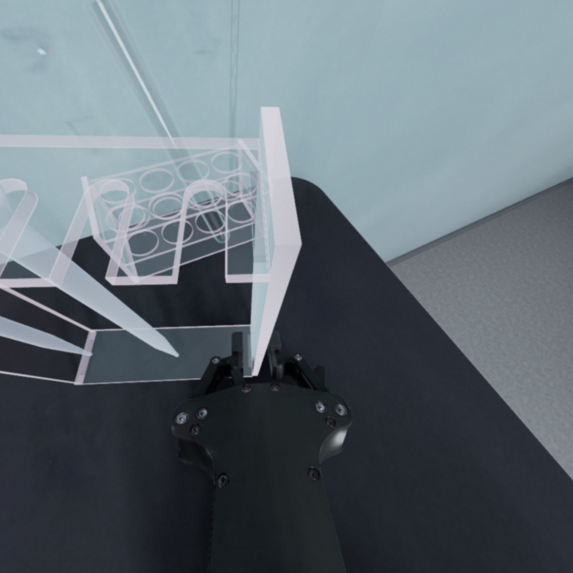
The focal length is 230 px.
> Say whether the arm needs to shift left or right to align with point (293, 294).
Pretty sure it's right.
> lateral delta fingertips to point (391, 342)
Use millimeters.
About 135 millimeters right.
> How much space is there between your fingertips and the thin glass rod at pixel (234, 5)? Use millimeters.
It measures 238 millimeters.
> How much up or down, in tool terms, separates the jaws' aim from point (40, 82)? Use millimeters.
Point (40, 82) is 171 millimeters up.
